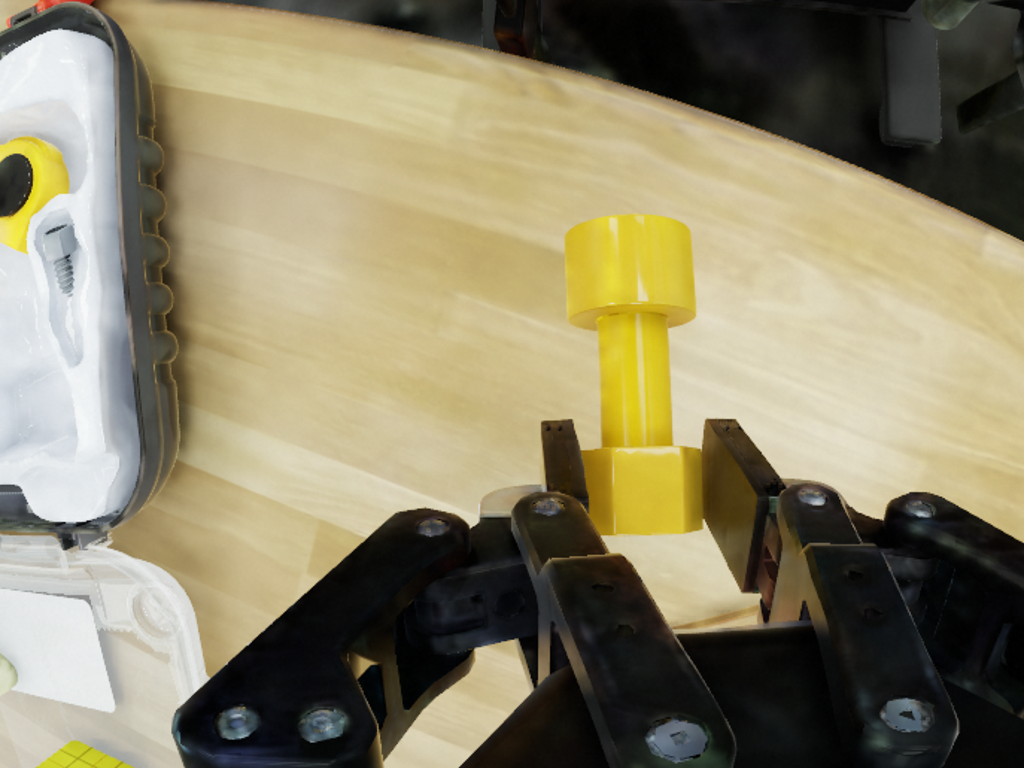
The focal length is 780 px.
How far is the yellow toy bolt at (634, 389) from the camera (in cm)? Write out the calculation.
Real size ≈ 6.5 cm
Opposite edges: (627, 214), (640, 534)
Apparent size = √((640 − 627)² + (534 − 214)²) = 320 px
Distance = focal length × real size ÷ apparent size = 780 × 6.5 ÷ 320 = 15.8 cm
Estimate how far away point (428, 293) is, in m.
0.300
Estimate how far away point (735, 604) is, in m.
0.298
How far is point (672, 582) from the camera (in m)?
0.301
